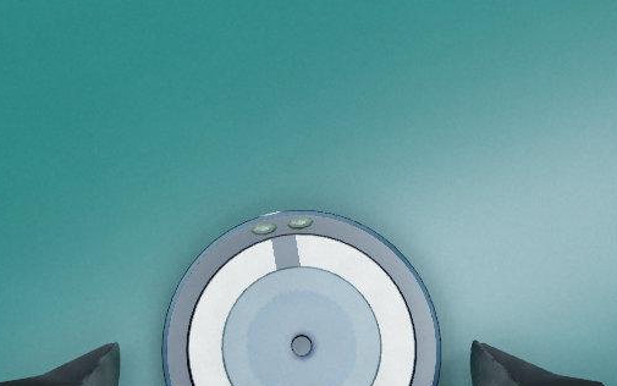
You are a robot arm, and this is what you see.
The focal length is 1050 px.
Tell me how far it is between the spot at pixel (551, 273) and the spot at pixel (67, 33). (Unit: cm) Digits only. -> 10.6
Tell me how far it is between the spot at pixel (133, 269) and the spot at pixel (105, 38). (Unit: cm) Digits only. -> 4.7
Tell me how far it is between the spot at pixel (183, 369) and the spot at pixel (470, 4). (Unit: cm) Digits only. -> 9.2
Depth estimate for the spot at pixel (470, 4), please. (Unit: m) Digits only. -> 0.212
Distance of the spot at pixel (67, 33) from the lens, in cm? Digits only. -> 20.9
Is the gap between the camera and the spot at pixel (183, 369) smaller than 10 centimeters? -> no
